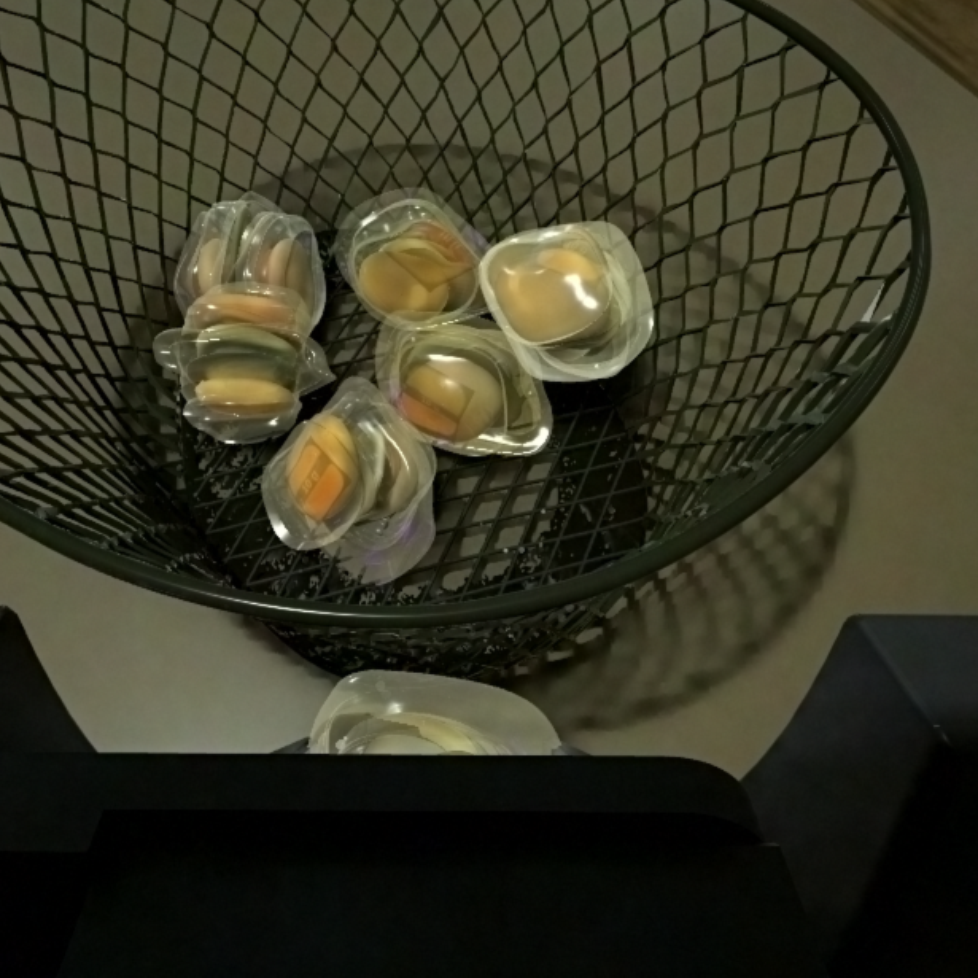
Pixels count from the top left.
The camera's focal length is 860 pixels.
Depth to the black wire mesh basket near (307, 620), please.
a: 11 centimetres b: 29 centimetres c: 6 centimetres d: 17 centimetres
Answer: a
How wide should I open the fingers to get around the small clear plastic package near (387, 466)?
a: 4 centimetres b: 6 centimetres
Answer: a
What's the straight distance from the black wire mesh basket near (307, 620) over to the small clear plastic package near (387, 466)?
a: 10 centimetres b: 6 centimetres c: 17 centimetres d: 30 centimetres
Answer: a
